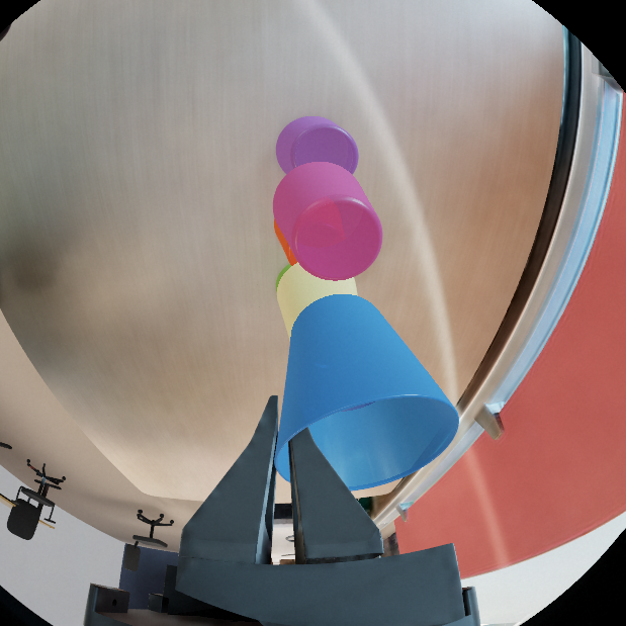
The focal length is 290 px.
distance camera the magenta plastic cup at pixel column 322, row 239
[a] 0.078 m [b] 0.114 m [c] 0.166 m
[c] 0.166 m
i need the depth for pixel column 264, row 426
[a] 0.098 m [b] 0.013 m [c] 0.025 m [d] 0.050 m
[a] 0.098 m
is pixel column 310, row 548 behind the blue plastic cup at pixel column 342, row 340 depth-wise
[a] No [b] Yes
[a] No
What depth does the camera see the purple plastic cup at pixel column 319, row 145 at?
[a] 0.206 m [b] 0.101 m
[a] 0.206 m
